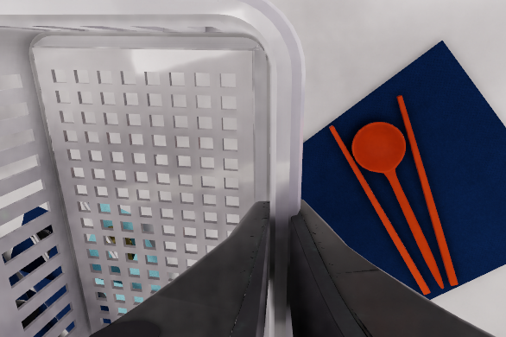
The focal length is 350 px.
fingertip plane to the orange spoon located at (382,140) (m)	0.14
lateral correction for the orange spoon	right
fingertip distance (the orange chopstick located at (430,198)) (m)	0.24
